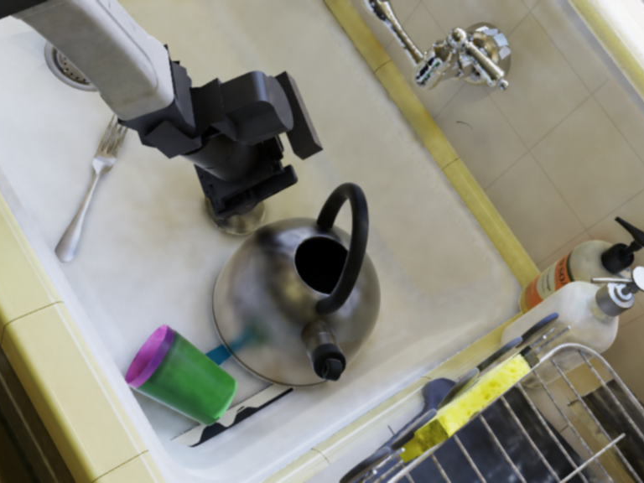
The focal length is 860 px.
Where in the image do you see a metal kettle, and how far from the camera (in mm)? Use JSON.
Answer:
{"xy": [281, 279], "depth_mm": 928}

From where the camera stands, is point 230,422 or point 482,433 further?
point 230,422

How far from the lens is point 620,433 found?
2.821 feet

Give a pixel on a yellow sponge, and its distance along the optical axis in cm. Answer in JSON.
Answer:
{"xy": [477, 392], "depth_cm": 69.6}

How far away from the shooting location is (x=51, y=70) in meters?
1.089

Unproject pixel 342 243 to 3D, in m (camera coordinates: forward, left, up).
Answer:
(0.974, -0.023, -0.002)

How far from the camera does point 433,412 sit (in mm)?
707

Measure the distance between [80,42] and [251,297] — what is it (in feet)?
1.166

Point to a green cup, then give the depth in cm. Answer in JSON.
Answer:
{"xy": [148, 357], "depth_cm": 94.7}

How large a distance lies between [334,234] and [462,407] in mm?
342

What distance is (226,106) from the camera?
823 millimetres

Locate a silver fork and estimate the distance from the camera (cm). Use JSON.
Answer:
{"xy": [60, 251], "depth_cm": 97.6}

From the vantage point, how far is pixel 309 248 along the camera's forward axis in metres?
1.095

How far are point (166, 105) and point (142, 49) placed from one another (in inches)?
2.32

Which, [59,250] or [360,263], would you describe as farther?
[59,250]

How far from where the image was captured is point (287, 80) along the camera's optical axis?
2.990ft

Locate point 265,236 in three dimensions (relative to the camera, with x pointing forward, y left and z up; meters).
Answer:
(0.966, 0.064, 0.005)

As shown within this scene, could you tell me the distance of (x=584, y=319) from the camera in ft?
2.722

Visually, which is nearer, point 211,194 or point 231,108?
point 231,108

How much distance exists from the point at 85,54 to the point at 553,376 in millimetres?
562

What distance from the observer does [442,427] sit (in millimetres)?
664
